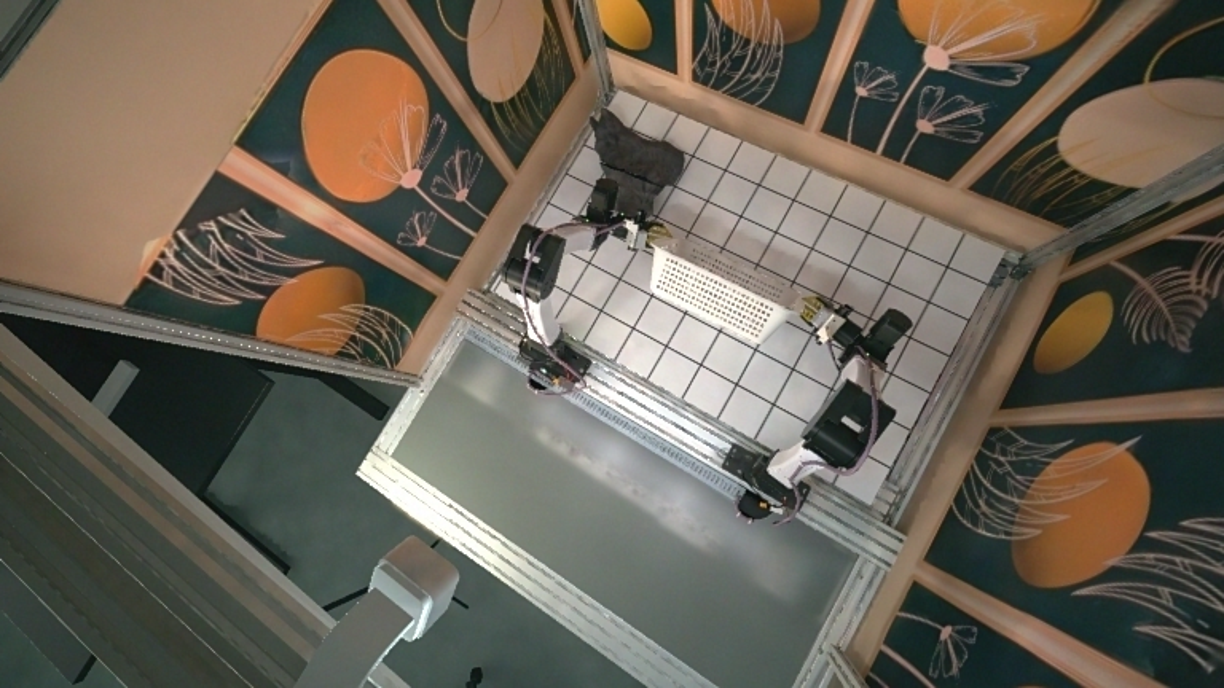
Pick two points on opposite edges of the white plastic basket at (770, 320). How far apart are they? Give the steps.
Physical size ~ 30.5 cm
Opposite edges: (653, 256), (784, 321)
Size in pixels = sqrt((784 - 653)**2 + (321 - 256)**2) = 146 px
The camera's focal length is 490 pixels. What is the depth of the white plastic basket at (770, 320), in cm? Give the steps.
Distance from the camera = focal length * physical size / size in pixels = 490 * 30.5 / 146 = 102.4 cm
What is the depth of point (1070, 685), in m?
0.579
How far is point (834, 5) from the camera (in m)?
0.886
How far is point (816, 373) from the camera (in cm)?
119.8
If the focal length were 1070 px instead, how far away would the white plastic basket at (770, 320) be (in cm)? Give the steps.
Distance from the camera = focal length * physical size / size in pixels = 1070 * 30.5 / 146 = 223.5 cm
